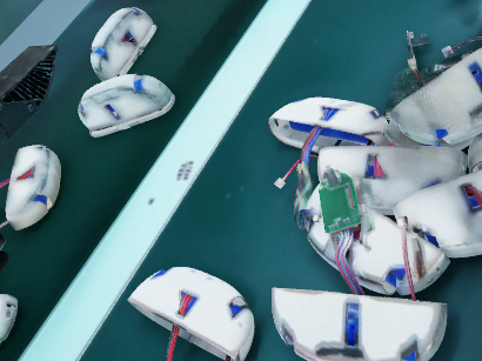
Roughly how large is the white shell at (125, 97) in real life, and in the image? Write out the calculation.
True size ~ 9.1 cm
Endpoints: (78, 113), (165, 84)
Apparent size = sqrt((165 - 78)**2 + (113 - 84)**2) = 92 px
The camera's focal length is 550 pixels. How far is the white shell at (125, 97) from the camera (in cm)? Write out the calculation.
Distance = focal length * true size / apparent size = 550 * 9.1 / 92 = 54.4 cm
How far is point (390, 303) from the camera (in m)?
0.27
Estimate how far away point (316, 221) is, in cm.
33.5
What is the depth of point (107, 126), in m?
0.54
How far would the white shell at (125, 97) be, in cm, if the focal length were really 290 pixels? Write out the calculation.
Distance = focal length * true size / apparent size = 290 * 9.1 / 92 = 28.7 cm
